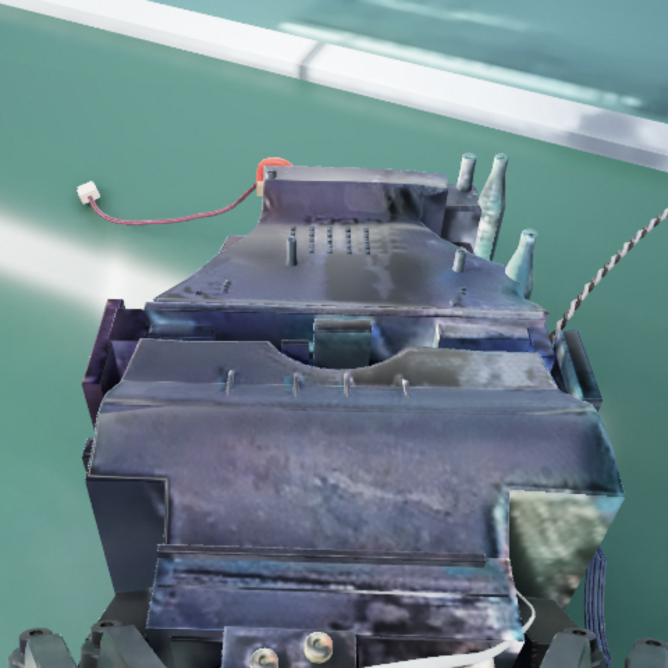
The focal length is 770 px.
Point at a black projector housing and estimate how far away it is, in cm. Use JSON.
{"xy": [348, 433], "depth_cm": 19.1}
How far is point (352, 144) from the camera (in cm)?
51.3
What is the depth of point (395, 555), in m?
0.163
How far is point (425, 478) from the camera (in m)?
0.188
